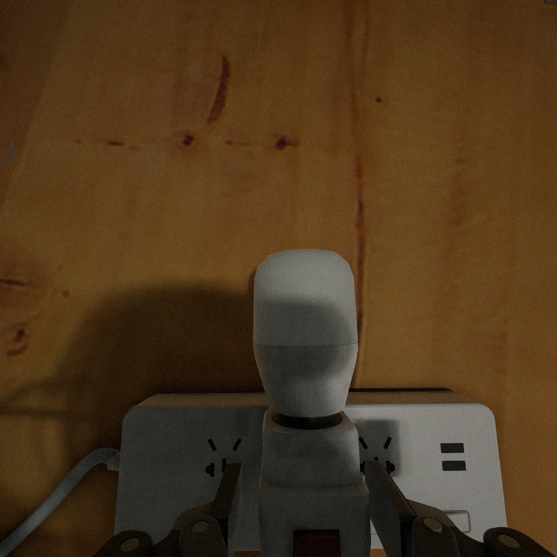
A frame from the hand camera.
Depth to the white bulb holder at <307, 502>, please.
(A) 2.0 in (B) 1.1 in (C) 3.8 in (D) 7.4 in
(C) 3.8 in

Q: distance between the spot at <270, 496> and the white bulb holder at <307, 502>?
0.5 in.

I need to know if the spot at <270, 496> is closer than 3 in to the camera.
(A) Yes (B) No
(B) No

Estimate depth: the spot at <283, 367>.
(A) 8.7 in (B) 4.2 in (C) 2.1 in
(B) 4.2 in

